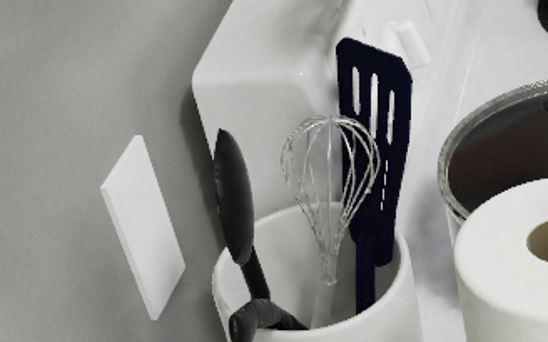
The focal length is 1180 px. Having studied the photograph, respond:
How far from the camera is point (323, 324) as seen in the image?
0.843 metres

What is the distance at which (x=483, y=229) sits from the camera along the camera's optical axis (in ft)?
2.114

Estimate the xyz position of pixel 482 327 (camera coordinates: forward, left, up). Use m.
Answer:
(0.621, -0.106, -0.081)

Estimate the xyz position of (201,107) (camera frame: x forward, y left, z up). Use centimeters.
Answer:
(83.8, 5.2, 4.5)

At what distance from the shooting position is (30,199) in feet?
2.228

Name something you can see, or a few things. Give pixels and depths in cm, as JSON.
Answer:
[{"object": "dark blue slotted spatula", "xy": [366, 237], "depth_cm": 81.5}, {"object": "black ladle", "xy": [234, 229], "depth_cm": 67.5}, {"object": "metal whisk", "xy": [319, 314], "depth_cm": 84.0}]

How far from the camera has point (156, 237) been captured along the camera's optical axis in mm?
827

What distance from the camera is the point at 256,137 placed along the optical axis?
84.2 cm

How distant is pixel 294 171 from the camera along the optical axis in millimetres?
816

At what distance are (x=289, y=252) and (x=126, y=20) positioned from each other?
211 millimetres

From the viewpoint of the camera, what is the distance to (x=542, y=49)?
4.283 ft

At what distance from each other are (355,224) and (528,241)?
21.2cm

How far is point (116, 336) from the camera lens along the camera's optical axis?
2.565 feet
